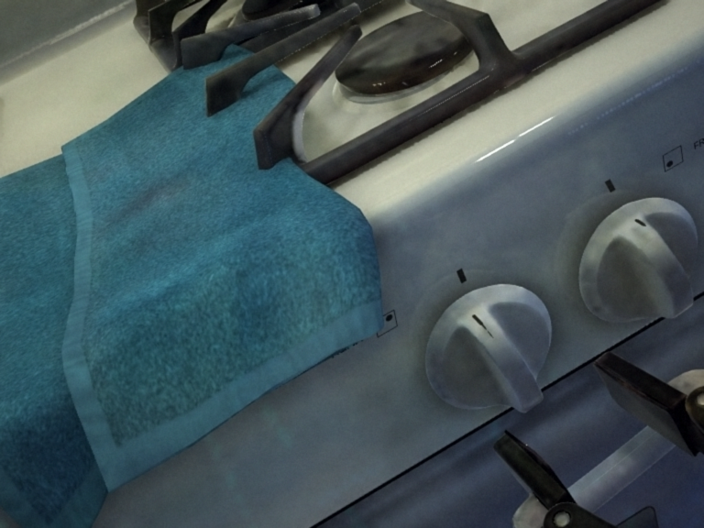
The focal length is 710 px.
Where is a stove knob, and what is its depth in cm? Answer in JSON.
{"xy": [503, 337], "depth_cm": 27.5}
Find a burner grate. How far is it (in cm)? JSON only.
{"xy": [555, 42], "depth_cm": 32.7}
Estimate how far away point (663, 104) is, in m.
0.298
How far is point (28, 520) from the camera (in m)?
0.256
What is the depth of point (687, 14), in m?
0.319
